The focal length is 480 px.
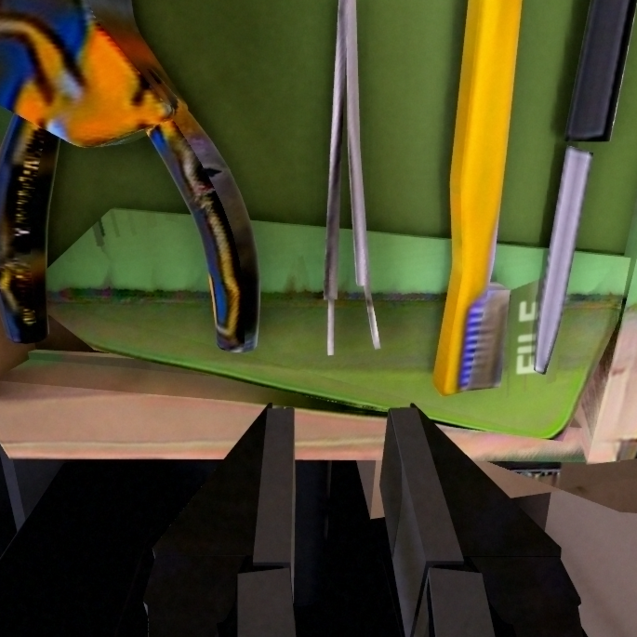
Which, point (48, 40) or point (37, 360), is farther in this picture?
point (37, 360)

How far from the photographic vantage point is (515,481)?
48.0cm

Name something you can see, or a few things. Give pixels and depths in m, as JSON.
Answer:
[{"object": "black screwdriver", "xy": [607, 73], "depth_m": 0.121}, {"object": "yellow brush", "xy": [488, 36], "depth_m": 0.115}, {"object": "steel tweezers", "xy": [331, 280], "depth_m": 0.143}]

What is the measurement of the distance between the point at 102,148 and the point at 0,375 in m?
0.08

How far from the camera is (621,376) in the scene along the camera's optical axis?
160 mm

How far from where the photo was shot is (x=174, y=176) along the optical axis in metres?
0.12

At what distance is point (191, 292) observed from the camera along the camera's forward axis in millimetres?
149

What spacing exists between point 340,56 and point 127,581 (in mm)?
656

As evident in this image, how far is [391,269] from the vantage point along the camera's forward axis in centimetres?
14.7

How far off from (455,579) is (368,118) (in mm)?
116

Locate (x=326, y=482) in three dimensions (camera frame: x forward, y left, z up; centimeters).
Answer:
(85.4, -1.4, -29.0)

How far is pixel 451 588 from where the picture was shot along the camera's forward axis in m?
0.07

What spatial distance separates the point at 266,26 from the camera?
12.8 centimetres

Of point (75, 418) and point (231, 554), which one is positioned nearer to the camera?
point (231, 554)

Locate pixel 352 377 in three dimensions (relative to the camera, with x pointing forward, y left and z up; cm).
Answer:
(15.9, -1.1, -1.9)

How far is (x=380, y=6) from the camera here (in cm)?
12.7

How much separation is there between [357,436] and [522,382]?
5.8 centimetres

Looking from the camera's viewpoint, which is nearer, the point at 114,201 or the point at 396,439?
the point at 396,439
